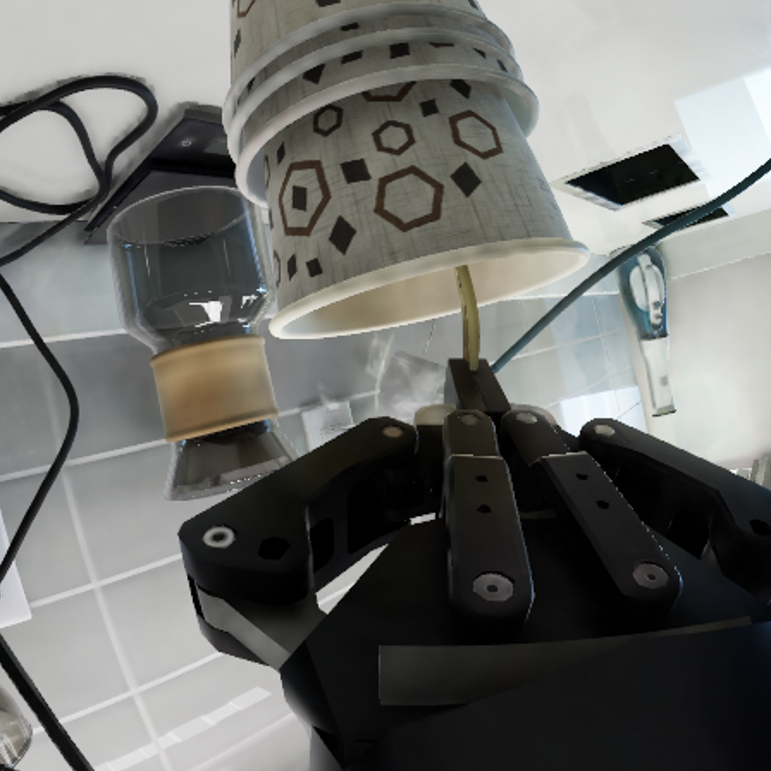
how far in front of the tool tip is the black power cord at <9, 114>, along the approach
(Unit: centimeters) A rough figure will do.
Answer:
Around 12 centimeters
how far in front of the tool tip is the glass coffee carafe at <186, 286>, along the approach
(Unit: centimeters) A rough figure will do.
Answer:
Around 20 centimeters
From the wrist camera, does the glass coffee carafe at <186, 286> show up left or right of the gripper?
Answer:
Left
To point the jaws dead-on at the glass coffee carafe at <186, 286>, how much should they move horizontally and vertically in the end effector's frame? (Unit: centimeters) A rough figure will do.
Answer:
Left: 15 centimeters / down: 2 centimeters
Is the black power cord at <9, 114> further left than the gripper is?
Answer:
Yep
